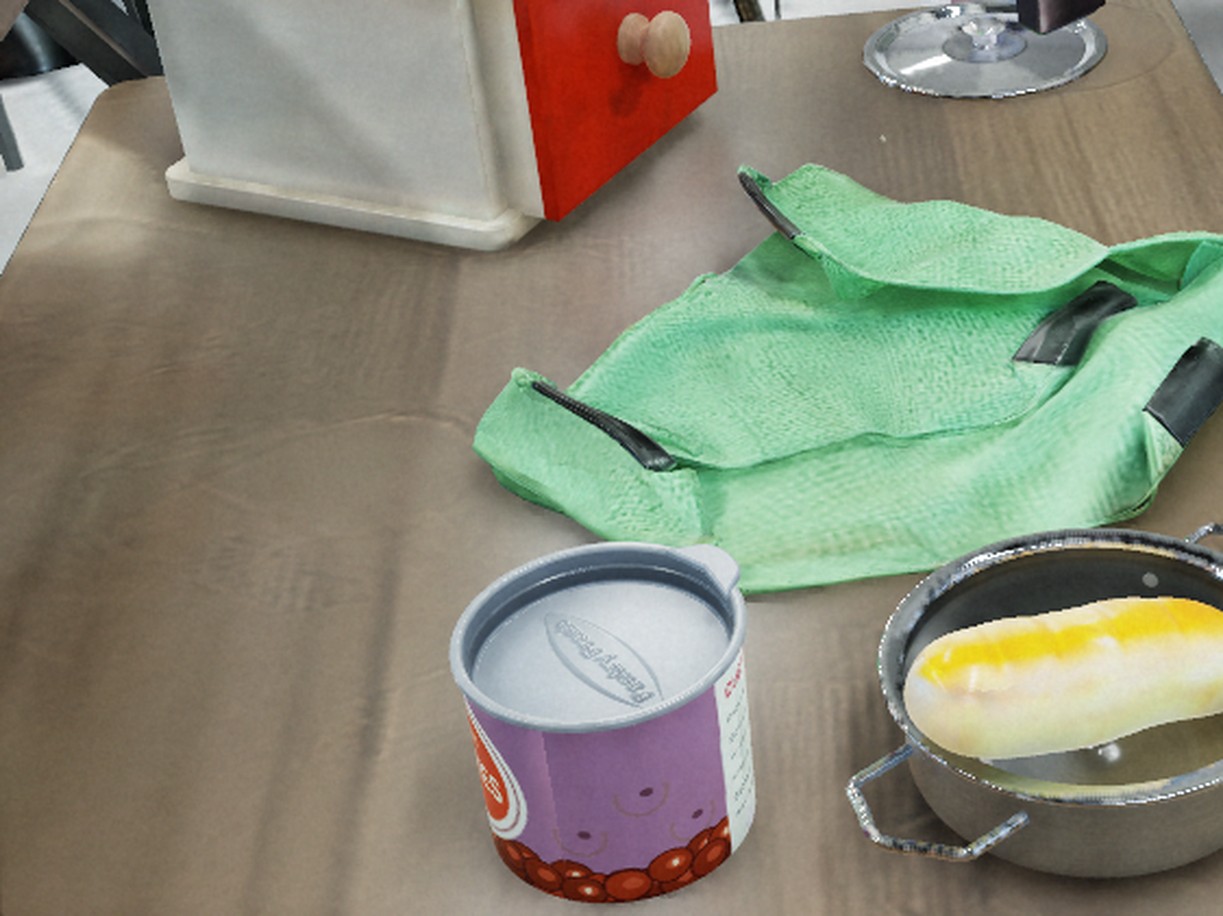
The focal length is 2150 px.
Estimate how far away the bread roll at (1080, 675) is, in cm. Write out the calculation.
True span ≈ 3.1 cm
Edge pixels: (1068, 609), (1093, 745)
Apparent span = √((1093 - 1068)² + (745 - 609)²) = 138 px
Distance from the camera = focal length · true span / apparent span = 2150 · 3.1 / 138 = 48.3 cm
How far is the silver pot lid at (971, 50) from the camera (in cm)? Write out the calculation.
True span ≈ 9.7 cm
Edge pixels: (864, 50), (1107, 50)
Apparent span = 1107 - 864 = 243 px
Distance from the camera = focal length · true span / apparent span = 2150 · 9.7 / 243 = 85.8 cm
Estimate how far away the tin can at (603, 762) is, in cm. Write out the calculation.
True span ≈ 8.2 cm
Edge pixels: (593, 544), (611, 902)
Apparent span = √((611 - 593)² + (902 - 544)²) = 358 px
Distance from the camera = focal length · true span / apparent span = 2150 · 8.2 / 358 = 49.2 cm
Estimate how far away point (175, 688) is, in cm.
55.5
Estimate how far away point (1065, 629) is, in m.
0.475
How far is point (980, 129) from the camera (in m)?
0.806
